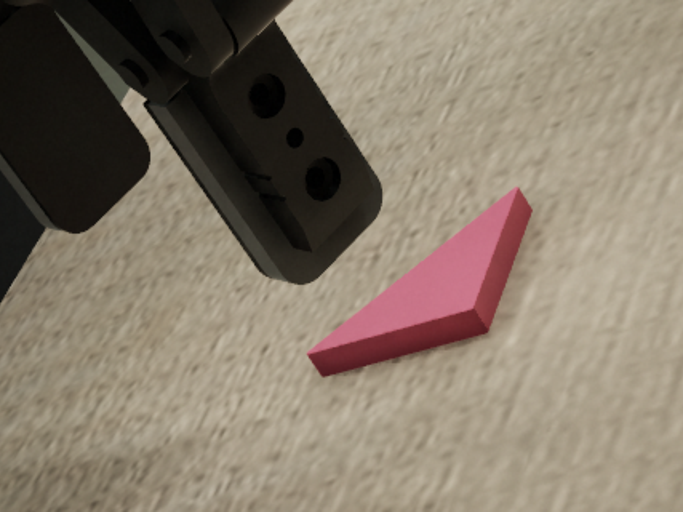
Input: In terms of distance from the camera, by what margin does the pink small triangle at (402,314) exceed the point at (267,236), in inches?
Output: approx. 3.3 in
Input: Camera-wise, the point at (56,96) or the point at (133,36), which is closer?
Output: the point at (133,36)
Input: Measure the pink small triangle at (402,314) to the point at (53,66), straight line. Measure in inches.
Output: approx. 3.1 in
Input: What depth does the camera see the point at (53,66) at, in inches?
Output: approx. 18.3 in
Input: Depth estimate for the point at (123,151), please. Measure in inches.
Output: approx. 18.7 in
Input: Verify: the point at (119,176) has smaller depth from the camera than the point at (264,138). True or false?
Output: false
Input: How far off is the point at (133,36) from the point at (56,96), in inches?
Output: approx. 3.2 in
